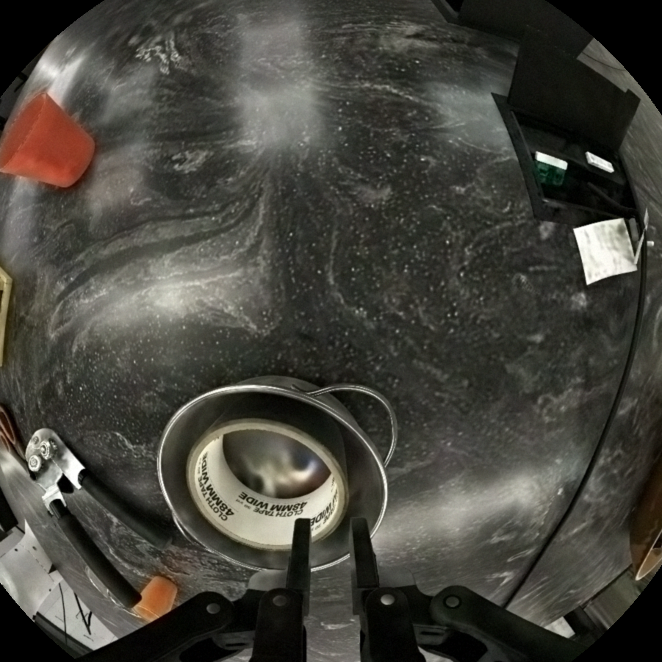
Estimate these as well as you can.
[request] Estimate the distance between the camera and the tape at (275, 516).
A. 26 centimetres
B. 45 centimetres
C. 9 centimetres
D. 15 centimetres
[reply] D. 15 centimetres
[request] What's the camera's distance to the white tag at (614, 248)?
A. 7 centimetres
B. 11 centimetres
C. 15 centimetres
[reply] C. 15 centimetres
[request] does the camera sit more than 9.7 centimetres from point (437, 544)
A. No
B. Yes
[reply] B. Yes
